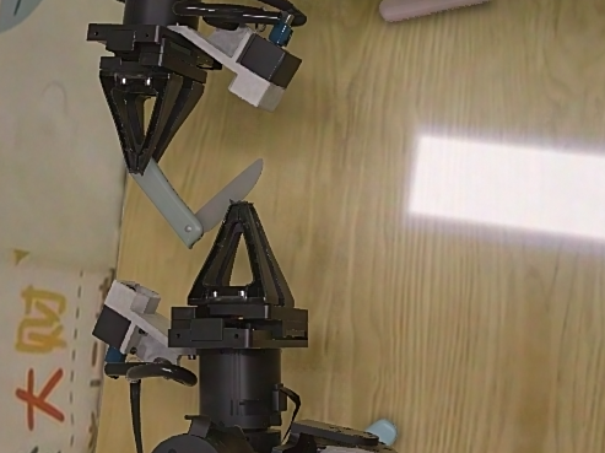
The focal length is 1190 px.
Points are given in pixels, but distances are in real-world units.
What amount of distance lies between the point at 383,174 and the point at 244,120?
0.14m

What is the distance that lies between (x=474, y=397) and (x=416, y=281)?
3.99 inches

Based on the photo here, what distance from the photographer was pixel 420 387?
0.97 m

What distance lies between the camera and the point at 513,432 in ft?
3.10

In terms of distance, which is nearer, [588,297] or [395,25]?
[588,297]

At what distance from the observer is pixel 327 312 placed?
100.0cm

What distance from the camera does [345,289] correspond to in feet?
3.27

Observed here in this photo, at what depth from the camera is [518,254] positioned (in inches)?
37.62

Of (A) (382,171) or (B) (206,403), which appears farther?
(A) (382,171)

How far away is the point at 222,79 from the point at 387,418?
32.5 cm

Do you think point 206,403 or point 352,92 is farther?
point 352,92

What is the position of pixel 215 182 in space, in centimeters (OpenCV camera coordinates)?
(-7.7, -3.9, 104.3)

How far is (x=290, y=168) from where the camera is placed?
102.2cm

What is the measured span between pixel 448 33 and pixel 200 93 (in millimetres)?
230

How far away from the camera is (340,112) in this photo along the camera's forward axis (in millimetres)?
1012

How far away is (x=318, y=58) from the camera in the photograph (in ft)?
3.35

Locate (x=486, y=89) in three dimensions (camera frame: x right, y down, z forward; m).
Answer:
(0.149, -0.112, 0.975)
